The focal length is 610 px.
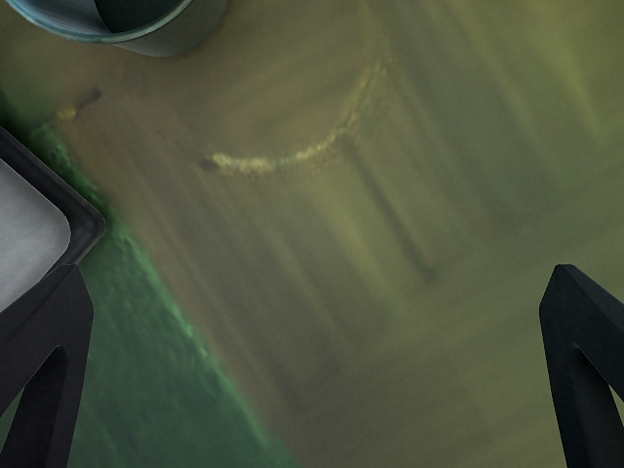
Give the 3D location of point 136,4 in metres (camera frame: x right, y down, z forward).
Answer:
(-0.237, -0.311, 0.833)

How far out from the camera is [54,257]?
71.6 centimetres

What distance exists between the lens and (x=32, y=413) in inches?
4.16

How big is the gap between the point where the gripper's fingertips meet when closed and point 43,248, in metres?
0.65

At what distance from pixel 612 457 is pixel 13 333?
0.10m

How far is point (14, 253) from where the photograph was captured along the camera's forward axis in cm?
68.3

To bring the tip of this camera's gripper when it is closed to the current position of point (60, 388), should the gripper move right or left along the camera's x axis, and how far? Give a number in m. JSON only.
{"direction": "left", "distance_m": 0.045}

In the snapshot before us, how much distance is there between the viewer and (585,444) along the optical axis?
10.4 cm

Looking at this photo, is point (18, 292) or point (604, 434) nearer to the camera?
point (604, 434)

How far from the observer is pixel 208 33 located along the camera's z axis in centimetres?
81.5

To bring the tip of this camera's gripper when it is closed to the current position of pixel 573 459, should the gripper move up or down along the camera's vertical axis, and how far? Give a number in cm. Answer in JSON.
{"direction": "down", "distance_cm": 3.0}

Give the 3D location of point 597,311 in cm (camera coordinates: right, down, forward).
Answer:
(4.5, 1.2, 9.8)

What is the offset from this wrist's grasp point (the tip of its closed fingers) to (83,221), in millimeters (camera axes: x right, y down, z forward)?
(-287, -25, 649)

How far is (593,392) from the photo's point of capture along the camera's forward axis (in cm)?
10.7

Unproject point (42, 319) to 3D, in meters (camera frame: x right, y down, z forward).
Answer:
(-0.044, 0.014, 0.100)

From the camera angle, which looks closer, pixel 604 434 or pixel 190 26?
pixel 604 434

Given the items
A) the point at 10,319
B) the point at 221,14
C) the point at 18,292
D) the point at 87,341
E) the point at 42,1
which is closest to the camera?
the point at 10,319

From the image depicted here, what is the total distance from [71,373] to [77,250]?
711 mm

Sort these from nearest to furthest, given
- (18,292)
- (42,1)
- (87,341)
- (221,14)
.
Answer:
1. (87,341)
2. (42,1)
3. (18,292)
4. (221,14)

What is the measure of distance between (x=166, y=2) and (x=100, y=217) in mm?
304

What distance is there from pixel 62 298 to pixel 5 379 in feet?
0.07

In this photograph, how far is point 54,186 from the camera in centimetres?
77.0

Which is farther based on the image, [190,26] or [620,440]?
[190,26]

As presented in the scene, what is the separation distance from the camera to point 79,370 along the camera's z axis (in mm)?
115

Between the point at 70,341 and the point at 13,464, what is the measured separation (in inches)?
0.86

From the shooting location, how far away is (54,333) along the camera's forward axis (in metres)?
0.10
